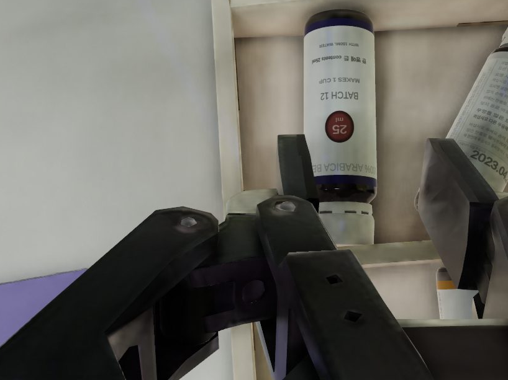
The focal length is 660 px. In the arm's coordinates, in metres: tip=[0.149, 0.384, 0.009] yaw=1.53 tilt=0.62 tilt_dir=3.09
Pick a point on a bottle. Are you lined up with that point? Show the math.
Bottle: at (353, 121)
Where the gripper would land, going straight down: (338, 188)
Offset right in the picture ≈ 0.005 m
Offset up in the picture ≈ 0.021 m
Picture right, in the arm's axes = (cos(yaw), sin(yaw)) = (cos(1.53), sin(1.53)) = (0.041, 0.999)
Picture up, in the arm's axes = (-sin(yaw), cos(yaw)) = (-0.999, 0.041)
Move = offset right × picture right + offset up × picture up = 0.005 × (0.041, 0.999) + 0.021 × (-0.999, 0.041) = (-0.021, 0.006) m
Goal = tip + move = (0.149, 0.384) + (-0.021, 0.006) = (0.128, 0.390) m
Length of the move = √((-0.021)² + 0.006²) = 0.022 m
Lined up (within 0.02 m)? 0.022 ≥ 0.02, so no
